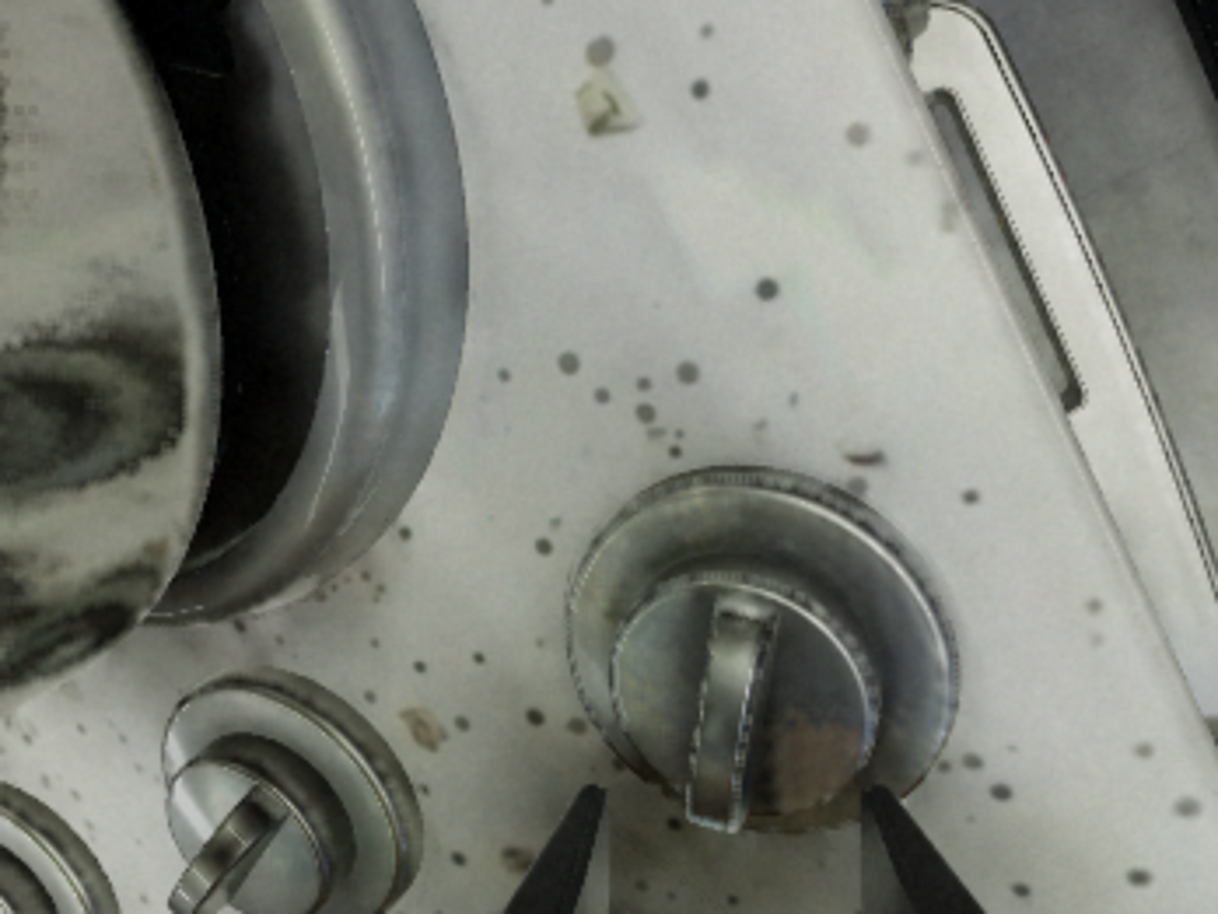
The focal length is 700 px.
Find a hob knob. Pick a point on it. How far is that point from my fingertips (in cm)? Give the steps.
Where the fingertips would meet: at (734, 839), depth ≈ 7.4 cm
Hob knob: at (722, 639), depth ≈ 7.5 cm
Ahead = object depth - fingertip depth = 7.5 - 7.4 = 0.1 cm
Right of the fingertips ≈ -0.1 cm
Down from the fingertips ≈ -2.1 cm
Straight-line distance = sqrt(ahead^2 + right^2 + down^2) = sqrt(0.1^2 + (-0.1)^2 + (-2.1)^2) = 2.1 cm
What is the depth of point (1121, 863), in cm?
8.9
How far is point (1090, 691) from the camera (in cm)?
8.5
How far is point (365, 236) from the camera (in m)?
0.081
